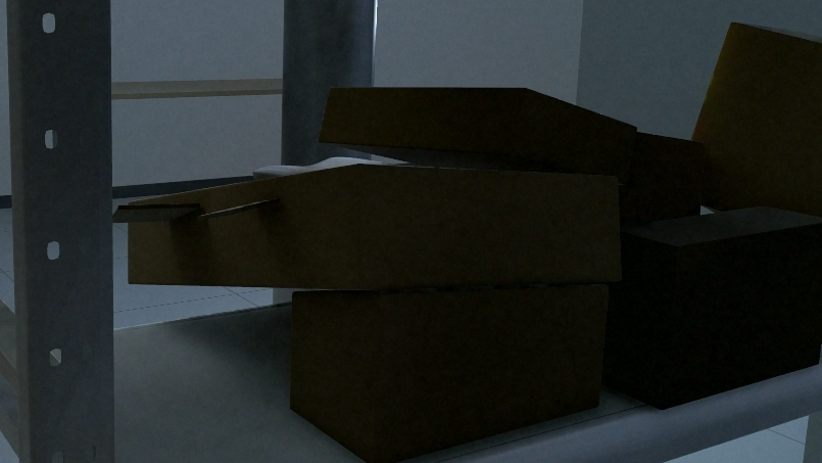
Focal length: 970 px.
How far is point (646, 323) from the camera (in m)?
0.81
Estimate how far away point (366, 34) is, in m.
1.61
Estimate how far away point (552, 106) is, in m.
0.81
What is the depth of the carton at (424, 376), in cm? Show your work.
Physical size ≈ 25.6 cm
Edge pixels: (290, 380), (602, 371)
Size in the image = √((602 - 290)² + (380 - 371)²) = 312 px
Depth = focal length · physical size / size in the image = 970 · 25.6 / 312 = 79.6 cm
